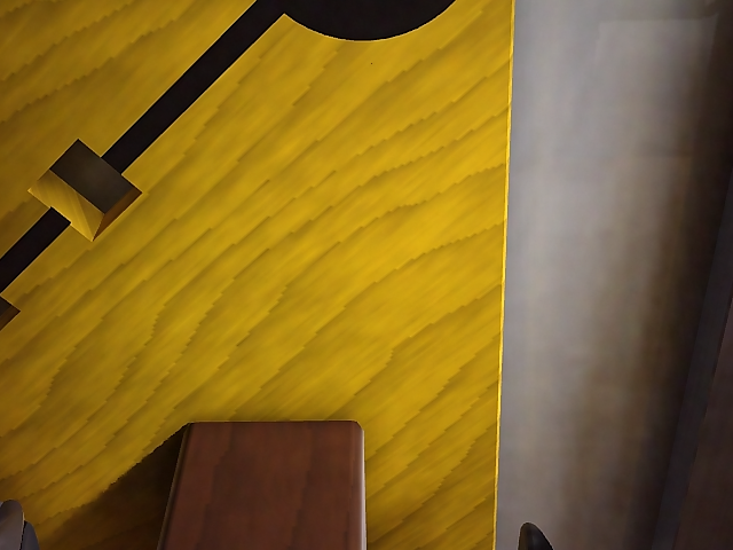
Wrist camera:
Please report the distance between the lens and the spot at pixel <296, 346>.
11.2 cm from the camera.
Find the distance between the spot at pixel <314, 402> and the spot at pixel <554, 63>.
My estimate is 4.7 cm.
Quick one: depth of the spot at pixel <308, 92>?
9.7 cm from the camera.
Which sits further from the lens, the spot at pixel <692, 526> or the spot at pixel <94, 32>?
The spot at pixel <692, 526>, by depth.
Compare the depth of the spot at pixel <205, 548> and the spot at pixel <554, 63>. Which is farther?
The spot at pixel <554, 63> is the more distant one.
